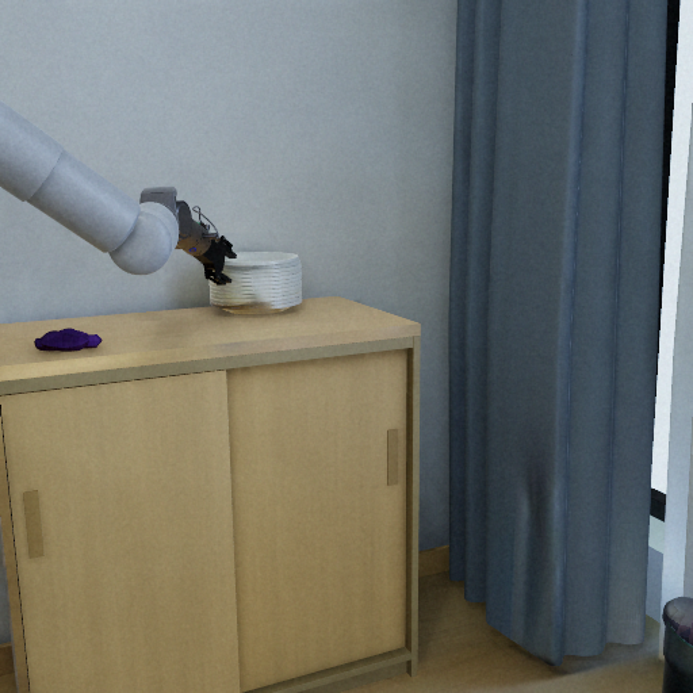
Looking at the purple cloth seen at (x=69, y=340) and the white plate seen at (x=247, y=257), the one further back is the white plate.
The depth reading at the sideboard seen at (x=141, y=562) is 151 cm.
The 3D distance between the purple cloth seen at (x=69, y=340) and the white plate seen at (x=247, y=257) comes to 54 cm.
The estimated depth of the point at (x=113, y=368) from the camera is 142 cm.
